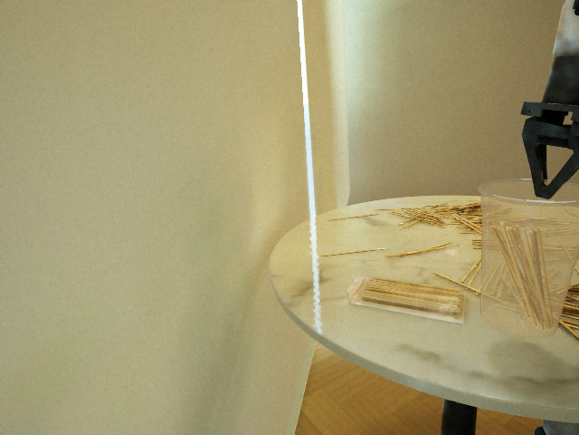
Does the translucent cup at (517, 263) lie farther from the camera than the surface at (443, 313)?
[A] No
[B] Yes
[A]
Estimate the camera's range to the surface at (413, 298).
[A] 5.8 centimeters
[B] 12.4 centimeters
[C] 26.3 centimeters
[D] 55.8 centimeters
[D]
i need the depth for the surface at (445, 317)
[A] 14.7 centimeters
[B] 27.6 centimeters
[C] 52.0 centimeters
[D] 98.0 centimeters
[C]
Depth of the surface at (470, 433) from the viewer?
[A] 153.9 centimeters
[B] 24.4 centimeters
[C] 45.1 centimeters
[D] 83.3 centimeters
[D]
